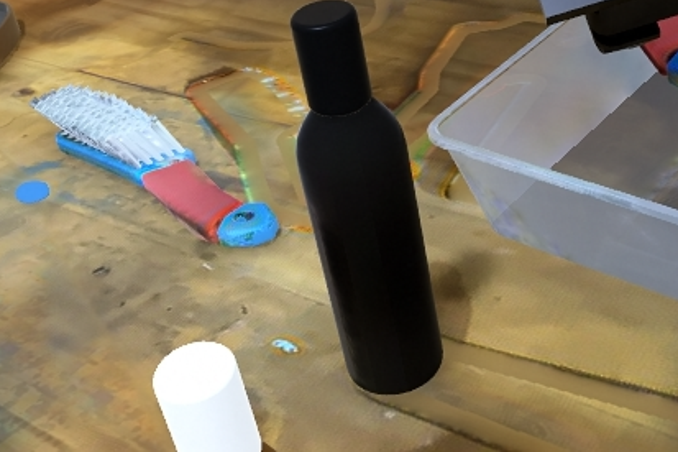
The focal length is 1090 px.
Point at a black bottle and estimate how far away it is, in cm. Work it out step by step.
Pixel: (371, 221)
Opposite edges: (320, 259), (423, 236)
Apparent span = √((423 − 320)² + (259 − 236)²) = 106 px
True span ≈ 3.6 cm
Distance from the camera = focal length × true span ÷ apparent span = 1090 × 3.6 ÷ 106 = 37.0 cm
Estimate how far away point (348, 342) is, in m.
0.39
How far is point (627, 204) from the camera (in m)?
0.38
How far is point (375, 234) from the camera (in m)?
0.36
